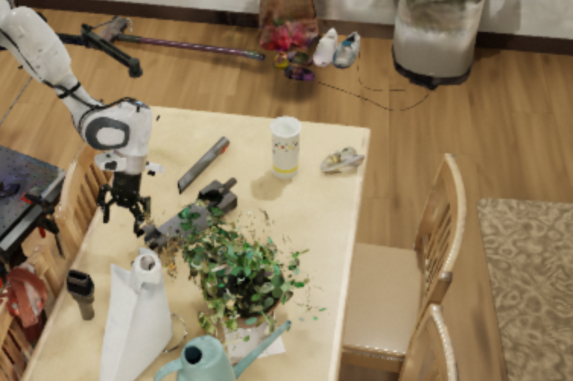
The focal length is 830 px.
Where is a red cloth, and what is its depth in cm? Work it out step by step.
Position in the image: (22, 287)
Opposite edges: (10, 315), (45, 283)
Span in the image = √((45 - 10)² + (315 - 283)²) = 47 px
Real span ≈ 11.5 cm
Distance = focal length · real span / span in the image = 830 · 11.5 / 47 = 203.1 cm
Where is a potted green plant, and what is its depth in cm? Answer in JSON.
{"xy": [234, 277], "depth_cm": 211.0}
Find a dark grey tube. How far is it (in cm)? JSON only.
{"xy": [212, 155], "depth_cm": 254.7}
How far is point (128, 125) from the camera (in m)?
2.073
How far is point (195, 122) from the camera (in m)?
2.704
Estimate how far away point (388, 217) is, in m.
3.325
